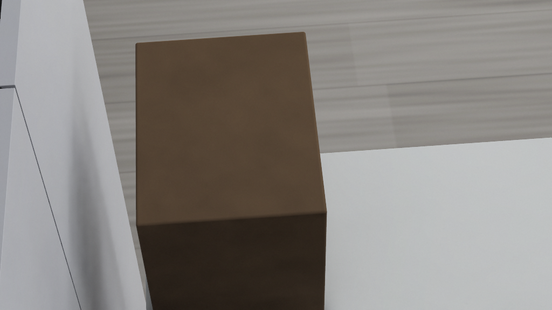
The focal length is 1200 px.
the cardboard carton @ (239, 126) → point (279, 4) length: 1.49 metres
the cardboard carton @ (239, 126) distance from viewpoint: 1.33 metres
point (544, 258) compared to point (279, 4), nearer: Point (544, 258)
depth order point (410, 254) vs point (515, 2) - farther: Point (515, 2)
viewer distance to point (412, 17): 2.75 metres
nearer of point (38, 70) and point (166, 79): Point (38, 70)
